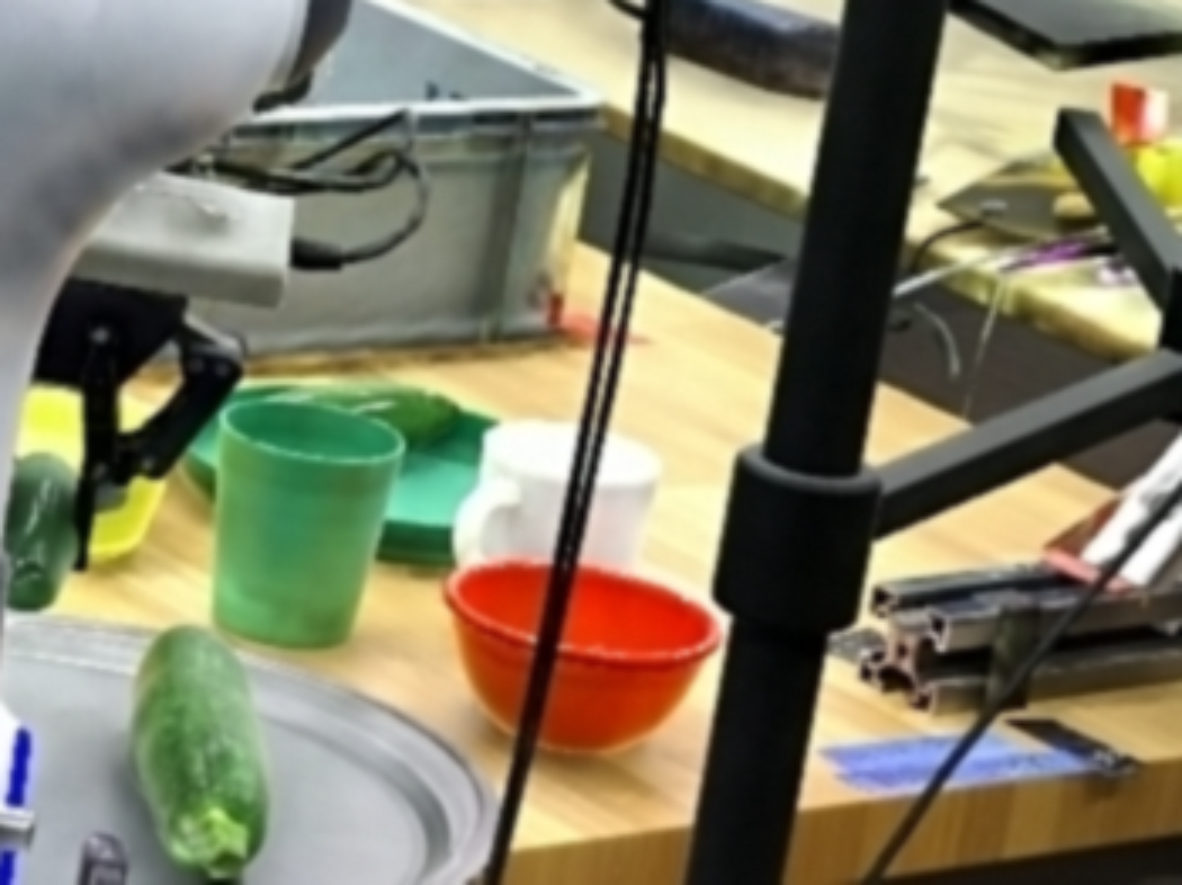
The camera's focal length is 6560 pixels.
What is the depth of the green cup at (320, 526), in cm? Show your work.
True size ≈ 6.6 cm
Edges: (216, 518), (381, 531)
Size in the image = √((381 − 216)² + (531 − 518)²) = 166 px
Distance from the camera = focal length × true size / size in the image = 6560 × 6.6 / 166 = 260.8 cm
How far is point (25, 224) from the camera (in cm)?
189.2
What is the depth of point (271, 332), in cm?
298.5
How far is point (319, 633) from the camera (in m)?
2.608
